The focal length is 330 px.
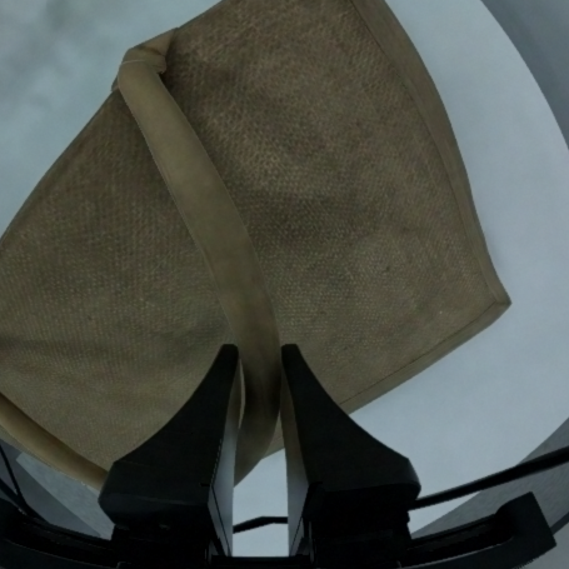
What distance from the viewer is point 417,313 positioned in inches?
8.14

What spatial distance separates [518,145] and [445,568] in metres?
0.302

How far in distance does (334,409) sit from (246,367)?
3.2cm

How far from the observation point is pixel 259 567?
0.174 ft

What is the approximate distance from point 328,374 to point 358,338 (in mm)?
35

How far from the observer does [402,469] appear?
54 mm

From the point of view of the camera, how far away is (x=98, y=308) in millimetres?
142

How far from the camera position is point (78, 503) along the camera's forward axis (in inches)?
49.37

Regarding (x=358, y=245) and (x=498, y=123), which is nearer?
(x=358, y=245)

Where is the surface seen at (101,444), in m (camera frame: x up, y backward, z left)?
(-0.126, -0.206, 0.140)

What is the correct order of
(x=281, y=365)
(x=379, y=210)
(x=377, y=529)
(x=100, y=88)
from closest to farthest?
(x=377, y=529) → (x=281, y=365) → (x=379, y=210) → (x=100, y=88)

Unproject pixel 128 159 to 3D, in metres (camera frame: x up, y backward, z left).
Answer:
(0.047, -0.106, 0.057)

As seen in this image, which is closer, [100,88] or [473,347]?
[100,88]

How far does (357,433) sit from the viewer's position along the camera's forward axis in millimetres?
71

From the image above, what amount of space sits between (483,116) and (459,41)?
0.069m

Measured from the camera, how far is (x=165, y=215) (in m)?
0.130

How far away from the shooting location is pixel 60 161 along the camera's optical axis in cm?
9.0
